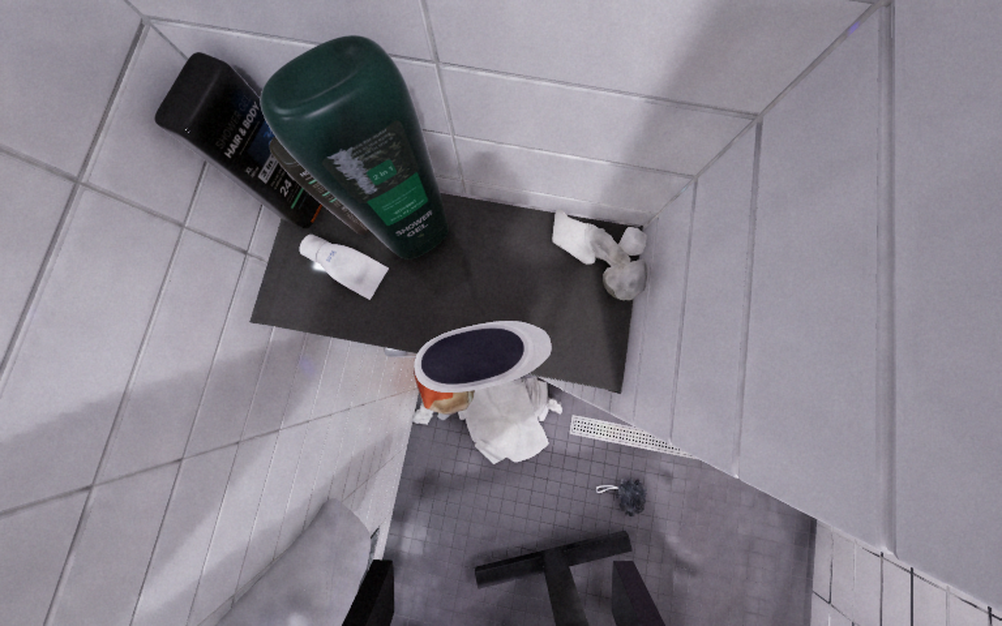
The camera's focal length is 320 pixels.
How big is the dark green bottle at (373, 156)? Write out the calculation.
Real span ≈ 19.0 cm
Endpoints: (304, 53), (429, 240)
Span in the image = √((429 − 304)² + (240 − 53)²) = 225 px
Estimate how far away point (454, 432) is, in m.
1.26
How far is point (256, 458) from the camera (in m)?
0.44
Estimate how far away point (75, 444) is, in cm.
24.7
